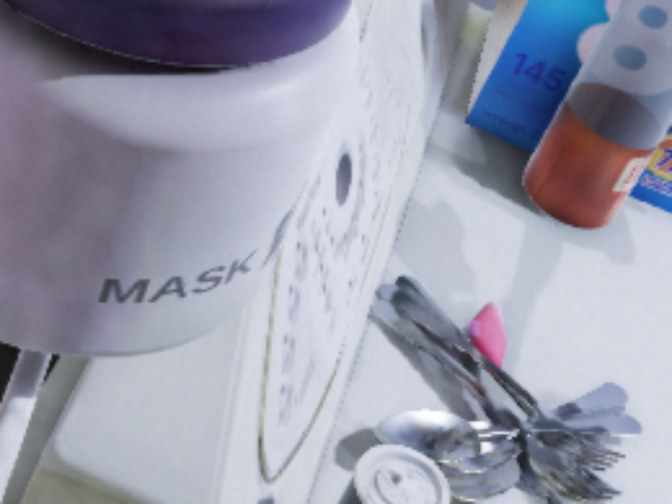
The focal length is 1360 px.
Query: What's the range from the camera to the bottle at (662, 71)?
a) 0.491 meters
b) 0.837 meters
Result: b
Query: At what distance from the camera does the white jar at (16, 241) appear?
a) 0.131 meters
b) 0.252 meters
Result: b
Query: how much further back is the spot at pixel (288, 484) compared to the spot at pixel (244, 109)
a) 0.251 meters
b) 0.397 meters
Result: b
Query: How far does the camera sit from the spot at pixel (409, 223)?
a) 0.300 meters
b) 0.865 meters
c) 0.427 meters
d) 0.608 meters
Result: b
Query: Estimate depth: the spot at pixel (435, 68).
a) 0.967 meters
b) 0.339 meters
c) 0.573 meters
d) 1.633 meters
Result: a
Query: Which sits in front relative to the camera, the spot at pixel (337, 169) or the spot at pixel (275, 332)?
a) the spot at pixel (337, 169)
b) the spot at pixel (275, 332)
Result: b
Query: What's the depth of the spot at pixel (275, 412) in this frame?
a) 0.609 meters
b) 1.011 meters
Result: a
